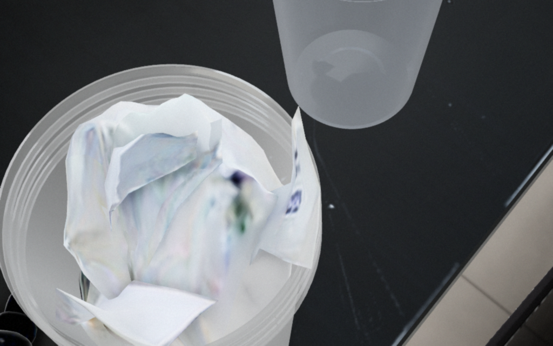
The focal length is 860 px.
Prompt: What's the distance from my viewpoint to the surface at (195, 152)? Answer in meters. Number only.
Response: 0.251

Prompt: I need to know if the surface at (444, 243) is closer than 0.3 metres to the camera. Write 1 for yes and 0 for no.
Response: 0

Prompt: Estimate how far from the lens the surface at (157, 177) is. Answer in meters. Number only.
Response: 0.244

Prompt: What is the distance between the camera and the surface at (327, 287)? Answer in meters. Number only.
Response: 0.367

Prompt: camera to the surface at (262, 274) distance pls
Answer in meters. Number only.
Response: 0.259

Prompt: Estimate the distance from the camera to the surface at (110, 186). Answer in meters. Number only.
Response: 0.249

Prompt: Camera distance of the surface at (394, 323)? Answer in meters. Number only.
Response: 0.359

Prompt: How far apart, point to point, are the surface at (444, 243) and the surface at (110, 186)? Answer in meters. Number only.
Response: 0.176

